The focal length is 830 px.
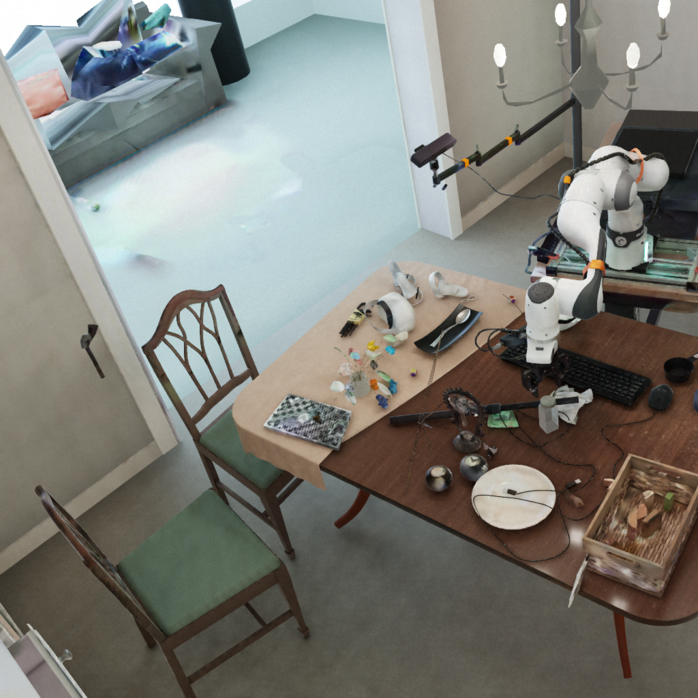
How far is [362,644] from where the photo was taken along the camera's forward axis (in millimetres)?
2853

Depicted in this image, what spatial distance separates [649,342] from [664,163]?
558 millimetres

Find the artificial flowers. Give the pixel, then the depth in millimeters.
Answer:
(360, 379), 2686 millimeters

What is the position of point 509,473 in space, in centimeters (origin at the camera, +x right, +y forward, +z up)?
(44.5, 228.8, -34.5)

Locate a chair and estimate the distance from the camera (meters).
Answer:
[219, 564], 2.676 meters

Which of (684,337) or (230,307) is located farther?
(230,307)

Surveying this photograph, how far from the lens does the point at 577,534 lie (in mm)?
2117

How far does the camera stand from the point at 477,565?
3005 mm

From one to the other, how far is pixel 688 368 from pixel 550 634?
99.6cm

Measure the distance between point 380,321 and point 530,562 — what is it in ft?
3.722

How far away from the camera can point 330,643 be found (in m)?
2.881

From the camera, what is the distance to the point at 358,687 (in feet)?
8.975

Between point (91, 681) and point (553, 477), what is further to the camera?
point (91, 681)

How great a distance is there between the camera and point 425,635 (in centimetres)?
283.2

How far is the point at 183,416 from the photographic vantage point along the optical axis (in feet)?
10.181

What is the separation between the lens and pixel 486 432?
2.450 metres

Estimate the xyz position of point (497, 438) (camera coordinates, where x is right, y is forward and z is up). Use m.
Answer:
(0.435, 2.423, -0.263)

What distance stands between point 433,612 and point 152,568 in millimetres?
980

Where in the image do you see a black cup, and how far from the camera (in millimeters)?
(680, 371), 2486 millimeters
